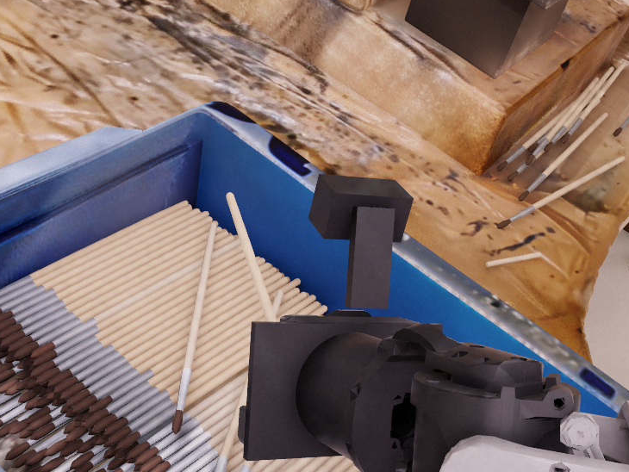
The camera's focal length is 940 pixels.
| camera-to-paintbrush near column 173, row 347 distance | 642 mm |
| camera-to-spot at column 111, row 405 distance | 595 mm |
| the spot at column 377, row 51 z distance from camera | 940 mm |
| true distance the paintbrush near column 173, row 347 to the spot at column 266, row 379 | 213 mm |
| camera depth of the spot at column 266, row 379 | 442 mm |
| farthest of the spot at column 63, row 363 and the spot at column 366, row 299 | the spot at column 63, row 363 |
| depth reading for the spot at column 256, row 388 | 440 mm |
